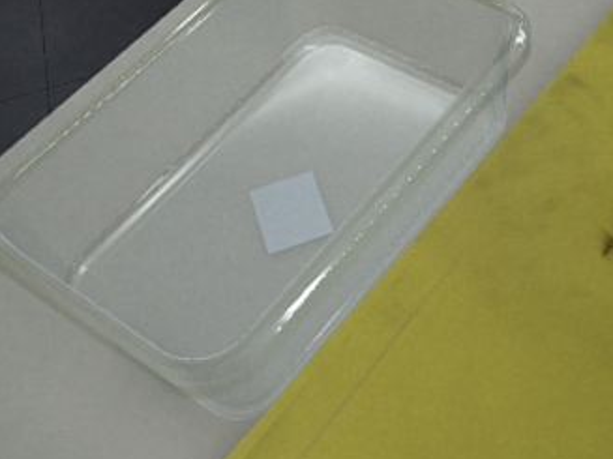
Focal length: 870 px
- Determine whether the clear container located at <257, 261> is located at a distance greater than 8.8 inches from the camera.
- yes
- How far away from the viewer does the point at <53, 351> sit? Report lengths in inches. A rough figure will do. Tell me briefly.
- Around 16 inches.
- Which object, the point at <576, 368> or the point at <30, 30>, has more distance to the camera? Answer in a sentence.
- The point at <30, 30> is farther.
- What distance is the point at <295, 428> from the camera at? Report lengths in inches. A rough figure will do. Tell me briefly.
- Estimated at 13 inches.
- Depth check: which is nearer the camera, the point at <593, 122> or the point at <531, 420>? Answer in a sentence.
- That's the point at <531, 420>.
- How much distance separates the camera from the point at <377, 388>? Report lengths in inches. A rough figure will do. Answer in a sentence.
- It's about 13 inches away.
